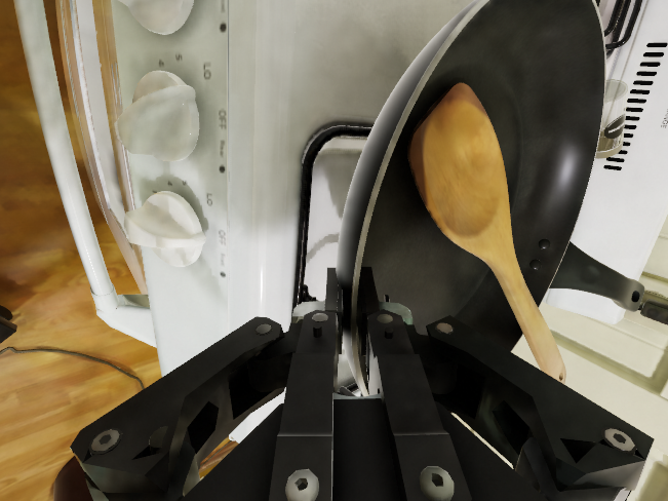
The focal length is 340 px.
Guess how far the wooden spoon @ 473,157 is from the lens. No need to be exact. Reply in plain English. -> From the lens, the wooden spoon @ 473,157 is about 21 cm away.
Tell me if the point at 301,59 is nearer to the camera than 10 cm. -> No.
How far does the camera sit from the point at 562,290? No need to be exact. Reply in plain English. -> The point at 562,290 has a depth from the camera of 54 cm.
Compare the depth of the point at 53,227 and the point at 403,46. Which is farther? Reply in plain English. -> Of the pair the point at 53,227 and the point at 403,46, the one farther out is the point at 53,227.
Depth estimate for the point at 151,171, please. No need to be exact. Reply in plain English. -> The range from the camera to the point at 151,171 is 24 cm.
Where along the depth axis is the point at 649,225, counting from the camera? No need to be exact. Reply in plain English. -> The point at 649,225 is at a depth of 47 cm.
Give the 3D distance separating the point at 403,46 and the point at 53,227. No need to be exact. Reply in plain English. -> From the point at 403,46 to the point at 53,227 it is 103 cm.
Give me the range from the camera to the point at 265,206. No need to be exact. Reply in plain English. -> The point at 265,206 lies at roughly 20 cm from the camera.
